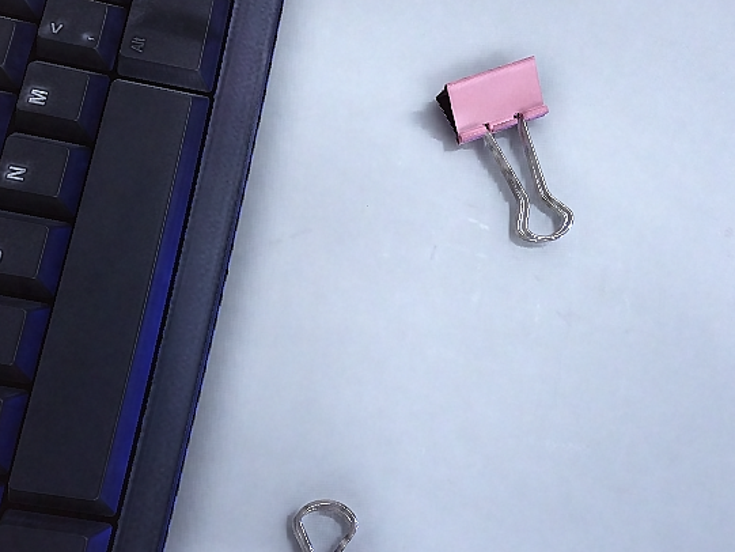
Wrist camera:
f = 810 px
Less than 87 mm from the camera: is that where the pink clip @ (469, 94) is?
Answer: no
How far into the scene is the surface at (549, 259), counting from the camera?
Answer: 210 mm
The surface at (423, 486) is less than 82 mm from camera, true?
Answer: no
